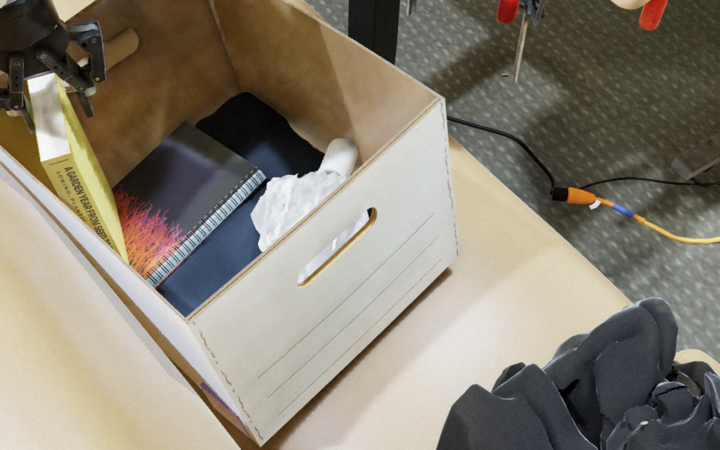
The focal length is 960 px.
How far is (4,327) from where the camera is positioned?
0.628m

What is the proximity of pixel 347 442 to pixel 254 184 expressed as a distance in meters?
0.314

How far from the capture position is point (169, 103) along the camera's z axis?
46.66 inches

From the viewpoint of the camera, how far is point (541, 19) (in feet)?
6.756

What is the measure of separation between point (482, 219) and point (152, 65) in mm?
432

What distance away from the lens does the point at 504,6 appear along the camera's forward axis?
4.008 ft

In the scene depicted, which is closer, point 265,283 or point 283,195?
point 265,283

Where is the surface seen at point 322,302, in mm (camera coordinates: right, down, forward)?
(-36, 73, 911)

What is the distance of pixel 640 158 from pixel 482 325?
890mm

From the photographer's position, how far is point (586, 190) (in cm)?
178.9

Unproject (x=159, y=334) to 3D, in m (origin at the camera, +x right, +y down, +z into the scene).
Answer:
(-0.203, 0.111, 0.976)

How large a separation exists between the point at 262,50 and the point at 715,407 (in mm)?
638

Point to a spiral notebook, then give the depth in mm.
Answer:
(164, 192), 1145 mm

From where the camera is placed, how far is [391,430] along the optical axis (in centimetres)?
102.6

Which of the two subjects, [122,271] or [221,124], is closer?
[122,271]

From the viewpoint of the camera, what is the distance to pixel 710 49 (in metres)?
2.020

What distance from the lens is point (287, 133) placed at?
1.186 meters

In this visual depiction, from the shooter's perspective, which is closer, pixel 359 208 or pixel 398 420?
pixel 359 208
